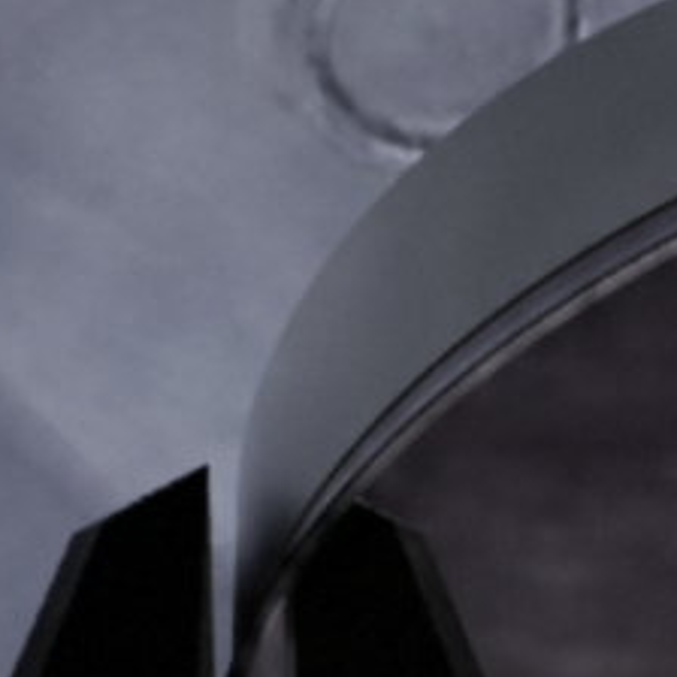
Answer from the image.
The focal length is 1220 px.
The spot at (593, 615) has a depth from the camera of 11.5 centimeters.
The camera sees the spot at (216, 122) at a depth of 18.3 centimeters.
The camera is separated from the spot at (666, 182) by 6.2 centimeters.
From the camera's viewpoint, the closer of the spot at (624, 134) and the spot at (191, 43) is the spot at (624, 134).
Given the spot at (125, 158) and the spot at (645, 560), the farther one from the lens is the spot at (125, 158).
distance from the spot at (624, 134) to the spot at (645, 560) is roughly 5.4 centimeters
